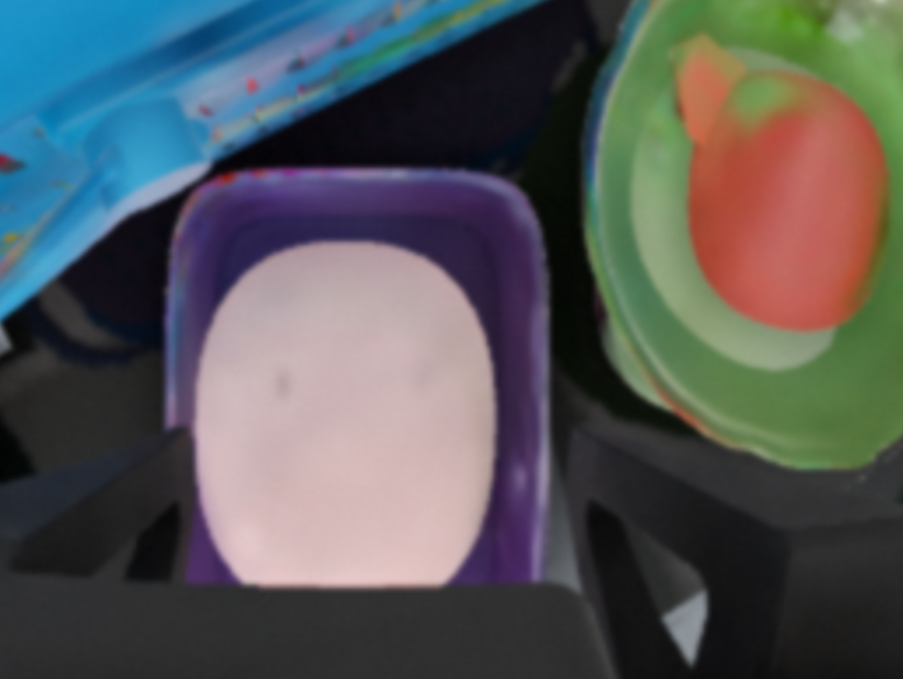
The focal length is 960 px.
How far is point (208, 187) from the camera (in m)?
0.199
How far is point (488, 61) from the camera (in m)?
0.233
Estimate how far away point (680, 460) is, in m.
0.119
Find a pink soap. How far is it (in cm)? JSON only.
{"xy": [320, 421], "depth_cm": 19.1}
